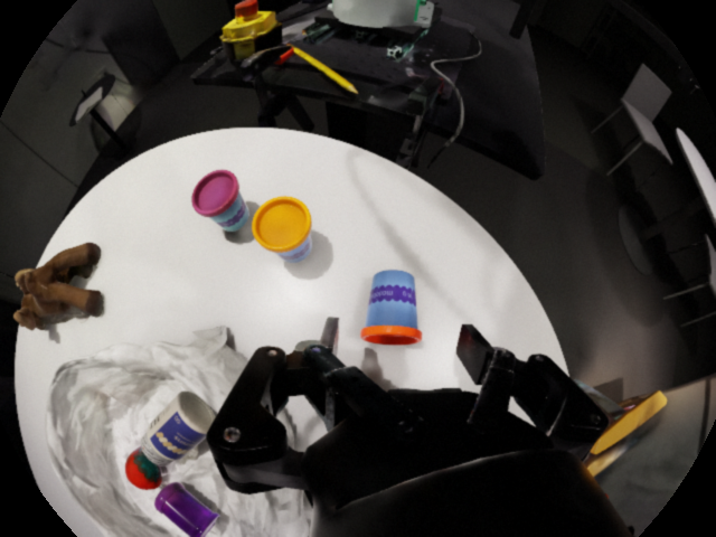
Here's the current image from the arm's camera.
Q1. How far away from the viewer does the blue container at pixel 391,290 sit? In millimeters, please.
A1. About 211 millimeters.

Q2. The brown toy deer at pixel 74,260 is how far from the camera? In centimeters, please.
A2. About 21.2 centimeters from the camera.

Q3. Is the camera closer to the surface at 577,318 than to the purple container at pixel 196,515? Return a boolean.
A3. False

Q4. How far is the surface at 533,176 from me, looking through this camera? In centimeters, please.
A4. That's 28.1 centimeters.

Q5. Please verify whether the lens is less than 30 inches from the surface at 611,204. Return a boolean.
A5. False

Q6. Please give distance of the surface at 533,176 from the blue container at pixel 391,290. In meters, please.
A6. approx 0.253 meters

